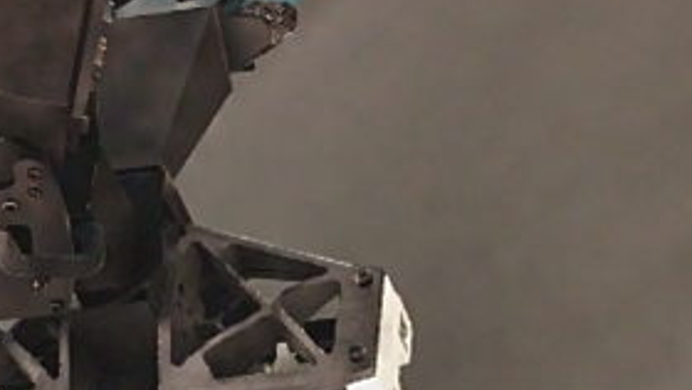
> So how far away from us is the spot at pixel (535,361) in this picture? I need it in cm. No need to be exact.
Roughly 77 cm.
> The spot at pixel (82,225) and the spot at pixel (515,253): which one is nearer to the camera?
The spot at pixel (82,225).
> Depth reading at the spot at pixel (268,191)? I need it in cm. No need to be exact.
Somewhere near 95 cm.
> From this vantage point, how far off is the spot at pixel (404,166)? I need it in cm. No need to be exact.
The depth is 89 cm.
> Taking 60 cm as the threshold, is the spot at pixel (421,166) beyond it from the camera? Yes or no?
yes
> Estimate how far the spot at pixel (404,166) lies from the spot at pixel (540,87) in the physical scene. I need it in cm. No need to be exact.
Just about 7 cm.
> Guess how far the spot at pixel (540,87) is from the lens. I need it in cm. No need to be exact.
Approximately 85 cm.
> Measure the straight-line distance from the spot at pixel (82,225) to the spot at pixel (421,166). I need it in cm. No need to be exact.
Close to 23 cm.
